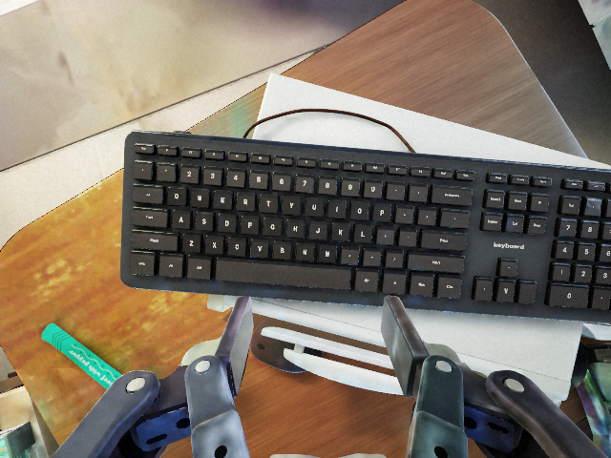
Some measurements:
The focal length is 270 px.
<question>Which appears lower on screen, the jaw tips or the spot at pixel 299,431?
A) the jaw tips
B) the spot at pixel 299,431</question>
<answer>B) the spot at pixel 299,431</answer>
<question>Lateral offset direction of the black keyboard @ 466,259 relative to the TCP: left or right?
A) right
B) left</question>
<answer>A) right</answer>
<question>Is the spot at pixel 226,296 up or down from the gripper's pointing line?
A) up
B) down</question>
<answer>B) down</answer>
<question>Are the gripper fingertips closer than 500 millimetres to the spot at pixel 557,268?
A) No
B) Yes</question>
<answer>B) Yes</answer>
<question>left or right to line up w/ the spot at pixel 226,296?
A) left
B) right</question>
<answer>A) left</answer>
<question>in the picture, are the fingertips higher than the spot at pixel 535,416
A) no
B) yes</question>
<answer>B) yes</answer>
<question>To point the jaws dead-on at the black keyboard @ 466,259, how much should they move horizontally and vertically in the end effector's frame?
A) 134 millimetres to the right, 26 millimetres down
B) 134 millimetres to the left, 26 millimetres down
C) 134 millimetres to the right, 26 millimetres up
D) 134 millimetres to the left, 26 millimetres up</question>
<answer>A) 134 millimetres to the right, 26 millimetres down</answer>
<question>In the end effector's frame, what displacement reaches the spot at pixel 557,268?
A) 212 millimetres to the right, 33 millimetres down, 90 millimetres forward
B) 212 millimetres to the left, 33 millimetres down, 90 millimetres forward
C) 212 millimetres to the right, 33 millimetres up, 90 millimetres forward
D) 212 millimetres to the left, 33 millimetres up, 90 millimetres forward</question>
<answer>A) 212 millimetres to the right, 33 millimetres down, 90 millimetres forward</answer>
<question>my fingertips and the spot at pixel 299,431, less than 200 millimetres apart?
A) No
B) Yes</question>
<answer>A) No</answer>
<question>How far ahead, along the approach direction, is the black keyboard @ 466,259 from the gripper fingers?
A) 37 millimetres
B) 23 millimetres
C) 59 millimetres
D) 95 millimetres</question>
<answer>D) 95 millimetres</answer>
